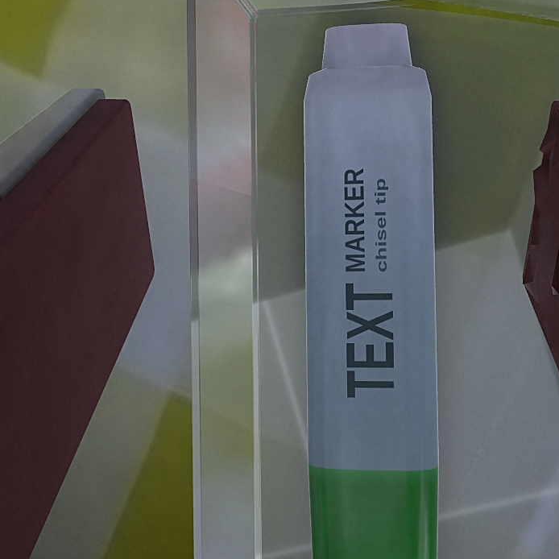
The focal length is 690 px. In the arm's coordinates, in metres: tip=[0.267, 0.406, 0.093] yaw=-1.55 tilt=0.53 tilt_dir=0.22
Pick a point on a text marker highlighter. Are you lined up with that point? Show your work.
Text marker highlighter: pixel (387, 466)
Where the gripper would land: (369, 213)
Offset right in the image ≈ 0.004 m
Offset up in the image ≈ -0.048 m
Image right, in the arm's axes = (cos(yaw), sin(yaw)) = (cos(-1.55), sin(-1.55)) = (0.021, -1.000)
Image up, in the arm's axes = (-sin(yaw), cos(yaw)) = (1.000, 0.021)
Move = offset right * image right + offset up * image up = 0.004 * (0.021, -1.000) + (-0.048) * (1.000, 0.021) = (-0.048, -0.005) m
New position = tip + move = (0.267, 0.406) + (-0.048, -0.005) = (0.219, 0.401) m
Distance to move = sqrt((-0.048)^2 + (-0.005)^2) = 0.048 m
Lined up (within 0.02 m)? 0.048 >= 0.02, so no
